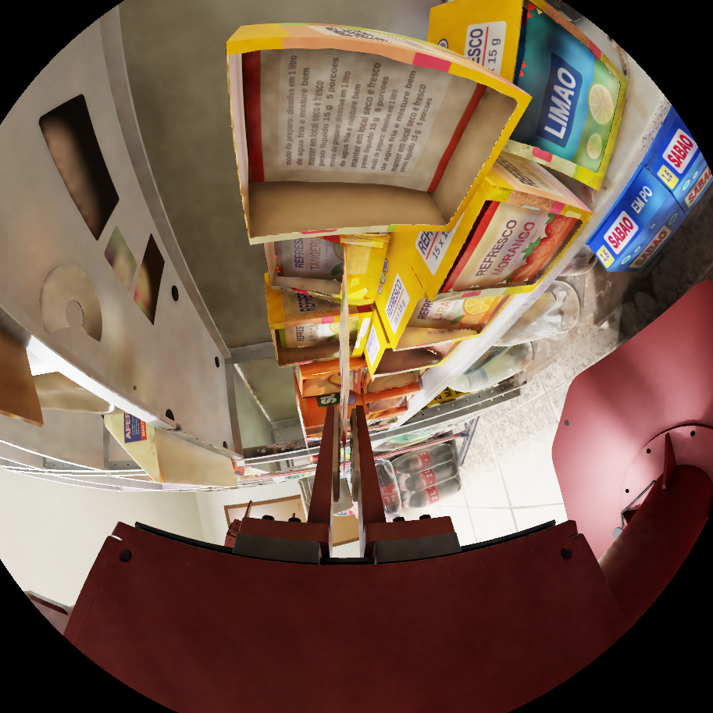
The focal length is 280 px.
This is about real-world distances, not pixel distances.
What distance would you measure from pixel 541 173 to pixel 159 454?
465 millimetres

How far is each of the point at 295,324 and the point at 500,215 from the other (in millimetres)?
220

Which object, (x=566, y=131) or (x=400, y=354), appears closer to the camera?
(x=566, y=131)

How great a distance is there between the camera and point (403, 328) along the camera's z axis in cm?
24.4

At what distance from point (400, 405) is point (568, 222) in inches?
17.79

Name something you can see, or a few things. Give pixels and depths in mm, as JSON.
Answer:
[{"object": "blue detergent boxes", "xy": [618, 251], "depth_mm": 277}]

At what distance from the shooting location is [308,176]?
12.8 centimetres

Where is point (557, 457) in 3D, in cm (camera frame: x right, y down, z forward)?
(42.2, 21.6, 45.8)

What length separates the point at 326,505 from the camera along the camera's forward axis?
82 mm

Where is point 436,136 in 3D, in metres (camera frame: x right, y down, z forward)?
(0.043, -0.112, 0.108)

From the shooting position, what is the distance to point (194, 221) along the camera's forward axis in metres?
0.358

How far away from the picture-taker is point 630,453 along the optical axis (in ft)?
0.942

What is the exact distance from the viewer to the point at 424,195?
0.507ft

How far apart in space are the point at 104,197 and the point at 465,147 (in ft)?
1.086

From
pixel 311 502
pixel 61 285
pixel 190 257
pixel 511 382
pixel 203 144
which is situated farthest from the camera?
pixel 511 382

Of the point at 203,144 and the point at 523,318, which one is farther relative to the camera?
the point at 523,318

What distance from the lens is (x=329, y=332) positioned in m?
0.349

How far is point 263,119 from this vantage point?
3.52 inches
